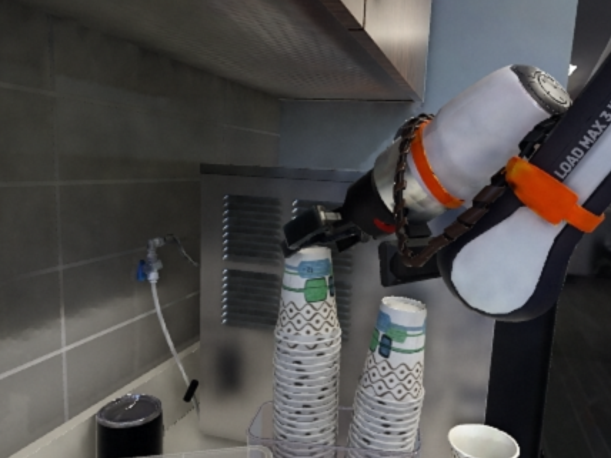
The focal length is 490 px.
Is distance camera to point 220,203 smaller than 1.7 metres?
Yes
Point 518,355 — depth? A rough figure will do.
0.64 metres
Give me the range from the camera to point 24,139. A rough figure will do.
0.57 metres
